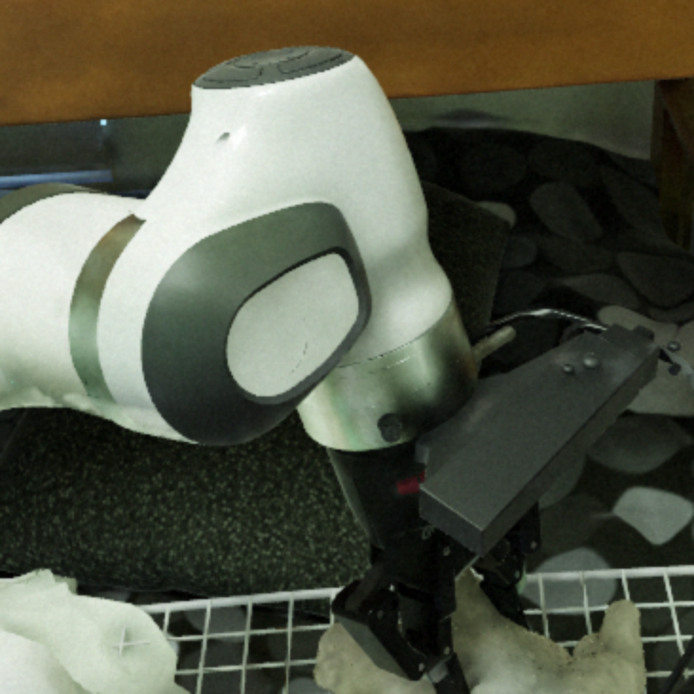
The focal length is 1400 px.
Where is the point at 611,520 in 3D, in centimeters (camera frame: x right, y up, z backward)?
(26.0, -17.1, -136.6)

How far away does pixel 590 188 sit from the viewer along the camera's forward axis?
6.394 feet

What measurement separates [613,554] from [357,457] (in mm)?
750

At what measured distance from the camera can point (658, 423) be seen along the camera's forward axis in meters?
1.475

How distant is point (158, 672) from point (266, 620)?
49.4 centimetres

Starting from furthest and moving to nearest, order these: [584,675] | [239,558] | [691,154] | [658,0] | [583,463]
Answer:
[691,154], [583,463], [239,558], [658,0], [584,675]

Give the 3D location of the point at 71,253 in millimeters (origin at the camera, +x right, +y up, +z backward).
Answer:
(-111, 38, -570)

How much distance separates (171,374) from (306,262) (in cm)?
6.9

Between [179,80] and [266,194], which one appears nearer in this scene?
[266,194]

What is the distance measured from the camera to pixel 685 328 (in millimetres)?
1614

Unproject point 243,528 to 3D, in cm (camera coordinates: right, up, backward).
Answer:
(-9.8, -17.3, -134.9)

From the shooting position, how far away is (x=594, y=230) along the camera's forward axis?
189.8 centimetres

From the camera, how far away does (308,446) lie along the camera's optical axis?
4.548ft

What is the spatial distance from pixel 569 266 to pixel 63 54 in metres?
1.029

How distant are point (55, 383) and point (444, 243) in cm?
111.1

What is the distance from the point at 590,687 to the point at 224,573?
0.669 meters

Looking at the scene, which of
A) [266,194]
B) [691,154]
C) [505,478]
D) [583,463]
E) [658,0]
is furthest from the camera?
[691,154]

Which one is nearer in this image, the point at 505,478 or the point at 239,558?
the point at 505,478

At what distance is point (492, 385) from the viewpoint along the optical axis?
0.656 metres

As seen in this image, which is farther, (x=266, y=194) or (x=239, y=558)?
(x=239, y=558)

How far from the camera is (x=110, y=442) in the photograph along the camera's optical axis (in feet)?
4.653

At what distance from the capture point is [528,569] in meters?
1.381

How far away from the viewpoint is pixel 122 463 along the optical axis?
4.597 ft
